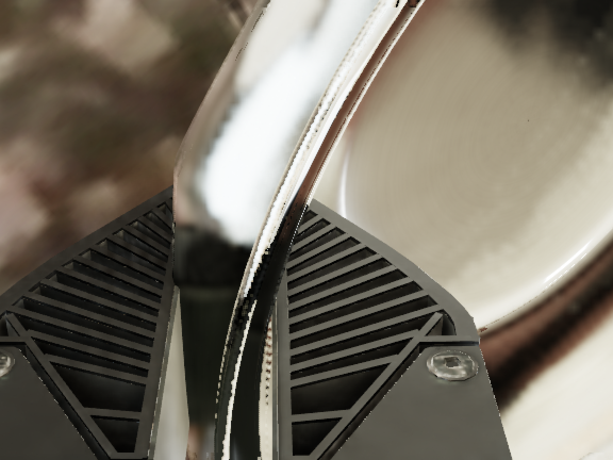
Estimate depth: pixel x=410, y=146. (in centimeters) ~17.2 centimetres
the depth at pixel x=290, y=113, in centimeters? ~10.7 centimetres
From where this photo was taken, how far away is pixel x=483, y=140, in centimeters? ~18.3 centimetres
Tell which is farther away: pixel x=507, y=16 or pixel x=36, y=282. Pixel x=507, y=16
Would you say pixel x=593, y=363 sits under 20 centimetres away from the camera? No
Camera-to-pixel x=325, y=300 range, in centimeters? ~12.4 centimetres
